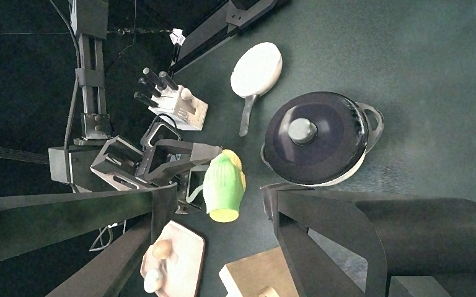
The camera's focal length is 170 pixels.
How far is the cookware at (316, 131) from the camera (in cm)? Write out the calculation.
Real size ≈ 11.2 cm
Opposite edges: (316, 91), (316, 184)
Apparent size = 184 - 91 = 93 px
Distance from the camera = focal length · real size / apparent size = 170 · 11.2 / 93 = 20.5 cm
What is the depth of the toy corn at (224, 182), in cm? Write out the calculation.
Real size ≈ 3.4 cm
Opposite edges: (203, 184), (242, 182)
Apparent size = √((242 - 203)² + (184 - 182)²) = 39 px
Distance from the camera = focal length · real size / apparent size = 170 · 3.4 / 39 = 14.8 cm
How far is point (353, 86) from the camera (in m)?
0.252
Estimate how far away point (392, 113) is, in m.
0.215
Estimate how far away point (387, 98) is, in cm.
22.2
